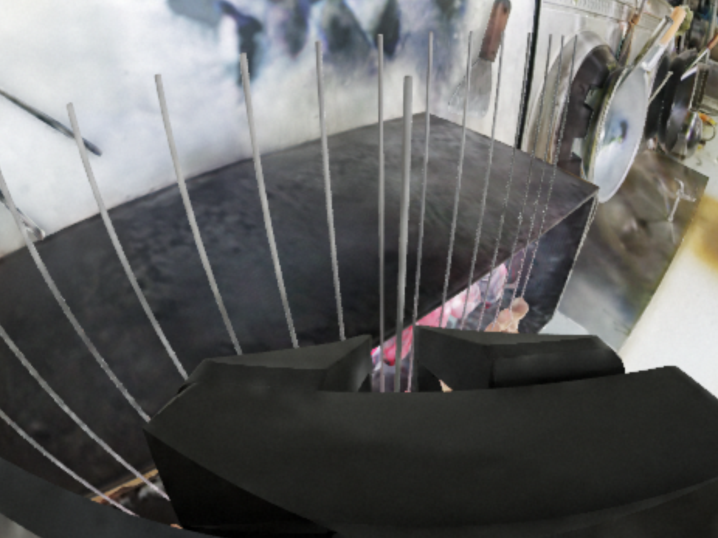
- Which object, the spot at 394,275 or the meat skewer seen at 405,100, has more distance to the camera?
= spot at 394,275
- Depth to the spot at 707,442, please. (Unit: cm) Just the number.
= 2.5
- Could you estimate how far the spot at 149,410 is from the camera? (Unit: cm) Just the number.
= 16.4
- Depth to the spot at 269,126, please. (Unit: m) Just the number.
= 0.366
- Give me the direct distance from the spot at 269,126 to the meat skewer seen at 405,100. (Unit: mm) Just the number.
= 339
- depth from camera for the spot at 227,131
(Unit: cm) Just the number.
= 34.1
